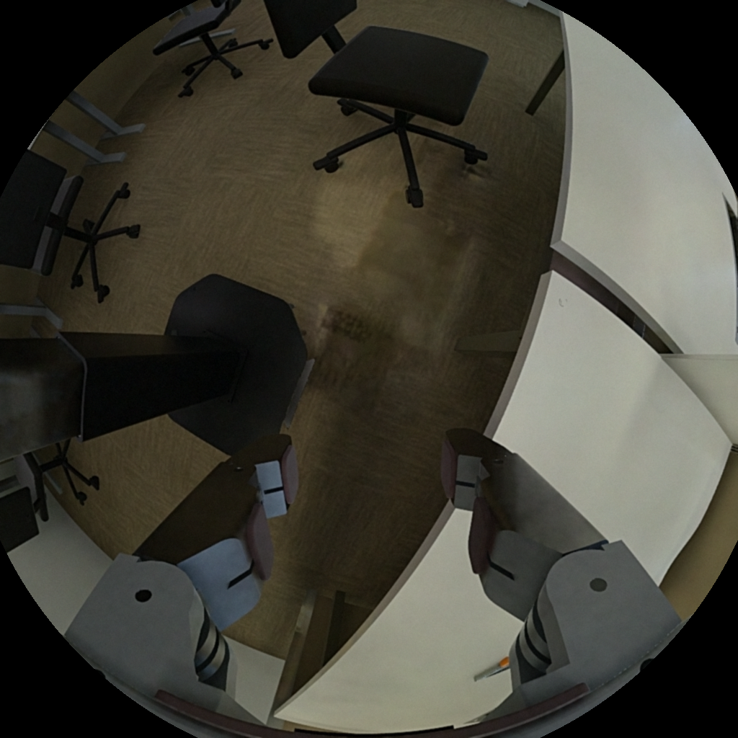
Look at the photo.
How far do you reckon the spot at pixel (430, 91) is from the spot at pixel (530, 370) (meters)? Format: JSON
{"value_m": 0.759}

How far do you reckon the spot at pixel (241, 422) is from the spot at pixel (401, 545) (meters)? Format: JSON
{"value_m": 0.863}

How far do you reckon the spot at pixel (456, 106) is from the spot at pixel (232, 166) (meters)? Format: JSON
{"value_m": 1.040}

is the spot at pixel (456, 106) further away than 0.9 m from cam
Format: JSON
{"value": false}

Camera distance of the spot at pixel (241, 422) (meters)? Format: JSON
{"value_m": 0.783}

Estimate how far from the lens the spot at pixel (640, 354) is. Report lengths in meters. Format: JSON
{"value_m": 0.248}

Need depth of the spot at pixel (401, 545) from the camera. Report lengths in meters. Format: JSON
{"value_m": 1.065}

